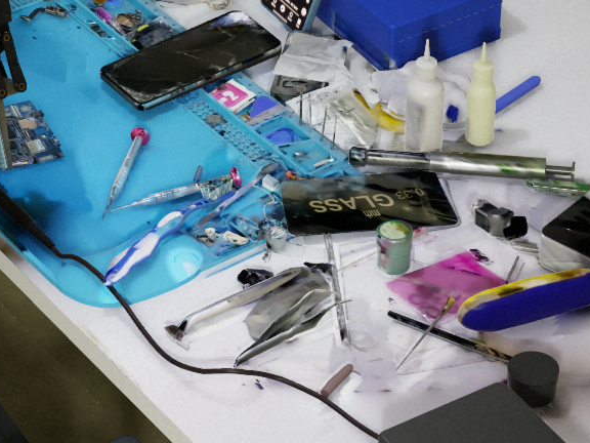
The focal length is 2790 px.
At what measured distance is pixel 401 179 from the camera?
2475 mm

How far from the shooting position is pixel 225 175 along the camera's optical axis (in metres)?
2.453

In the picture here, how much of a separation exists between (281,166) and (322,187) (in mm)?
52

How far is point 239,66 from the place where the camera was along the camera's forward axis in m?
2.588

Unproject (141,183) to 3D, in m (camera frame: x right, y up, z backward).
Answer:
(-0.136, 0.034, -2.478)

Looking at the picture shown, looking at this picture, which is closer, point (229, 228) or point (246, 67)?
point (229, 228)

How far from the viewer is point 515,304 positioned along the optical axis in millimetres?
2304

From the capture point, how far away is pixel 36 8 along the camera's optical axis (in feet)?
8.813

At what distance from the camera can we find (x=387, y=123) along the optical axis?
2543 mm

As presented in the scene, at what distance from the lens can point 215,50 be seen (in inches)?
102.52

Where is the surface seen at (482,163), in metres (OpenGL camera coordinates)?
(0.167, 0.051, -2.478)

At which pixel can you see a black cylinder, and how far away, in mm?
(527, 372), 2247 mm

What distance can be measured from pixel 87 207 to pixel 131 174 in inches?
2.36

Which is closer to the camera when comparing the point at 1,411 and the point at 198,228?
the point at 198,228

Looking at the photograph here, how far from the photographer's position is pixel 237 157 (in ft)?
8.229

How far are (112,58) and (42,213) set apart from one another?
9.46 inches

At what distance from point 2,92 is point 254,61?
0.277 metres

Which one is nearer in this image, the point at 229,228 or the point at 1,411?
the point at 229,228

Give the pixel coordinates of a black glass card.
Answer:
(360, 195)
